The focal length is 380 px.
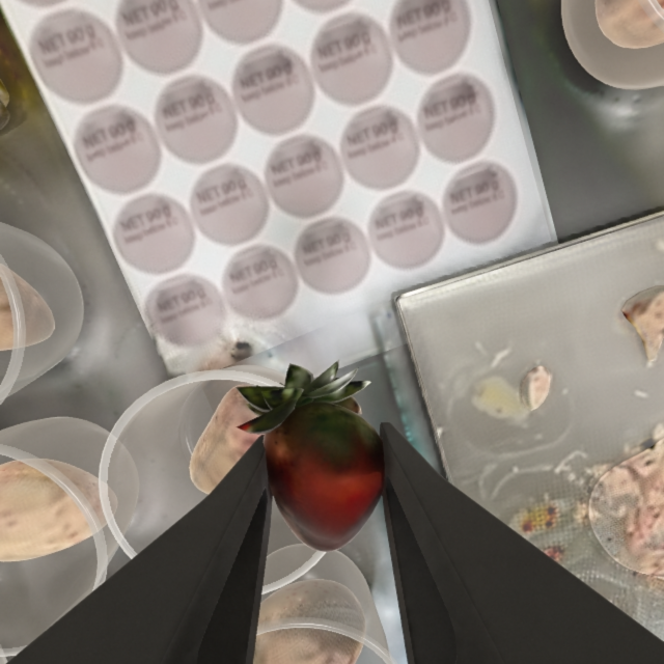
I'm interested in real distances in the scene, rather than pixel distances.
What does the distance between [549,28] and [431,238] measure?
110 mm

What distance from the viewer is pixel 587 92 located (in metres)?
0.185

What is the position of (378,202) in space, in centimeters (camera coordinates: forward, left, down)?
(19.0, -2.3, -6.4)

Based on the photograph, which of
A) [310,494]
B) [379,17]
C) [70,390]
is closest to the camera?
[310,494]

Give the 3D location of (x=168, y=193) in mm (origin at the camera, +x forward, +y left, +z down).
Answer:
(184, 79, -67)

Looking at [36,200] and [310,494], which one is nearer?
[310,494]

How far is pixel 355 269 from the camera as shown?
195 mm

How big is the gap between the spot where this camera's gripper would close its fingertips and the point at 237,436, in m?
0.058

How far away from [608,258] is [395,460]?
0.592ft

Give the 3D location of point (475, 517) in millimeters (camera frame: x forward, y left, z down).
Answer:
(64, -24, 31)

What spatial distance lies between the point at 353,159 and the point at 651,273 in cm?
16.5

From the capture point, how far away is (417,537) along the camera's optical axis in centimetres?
7.2

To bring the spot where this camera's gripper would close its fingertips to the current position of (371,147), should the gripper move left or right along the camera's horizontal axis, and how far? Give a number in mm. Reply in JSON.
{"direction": "right", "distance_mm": 21}

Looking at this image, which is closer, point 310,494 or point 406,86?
point 310,494

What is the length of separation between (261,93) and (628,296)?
211mm

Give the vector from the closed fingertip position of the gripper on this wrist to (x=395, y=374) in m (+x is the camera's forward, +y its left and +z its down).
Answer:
(0.092, -0.036, -0.011)

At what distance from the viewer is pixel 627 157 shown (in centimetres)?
19.0

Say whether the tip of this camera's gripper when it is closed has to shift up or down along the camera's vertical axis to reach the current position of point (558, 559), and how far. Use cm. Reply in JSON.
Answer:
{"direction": "down", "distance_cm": 10.1}

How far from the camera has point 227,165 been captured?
0.607 feet

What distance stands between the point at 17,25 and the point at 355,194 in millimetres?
166

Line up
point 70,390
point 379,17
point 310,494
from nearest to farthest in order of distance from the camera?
point 310,494 < point 379,17 < point 70,390

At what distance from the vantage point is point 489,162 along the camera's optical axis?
0.188m

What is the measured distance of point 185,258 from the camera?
0.617ft

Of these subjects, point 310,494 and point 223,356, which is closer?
point 310,494

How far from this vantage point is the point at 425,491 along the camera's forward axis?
0.237 feet

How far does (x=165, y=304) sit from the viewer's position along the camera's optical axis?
189mm

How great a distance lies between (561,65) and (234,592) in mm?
249
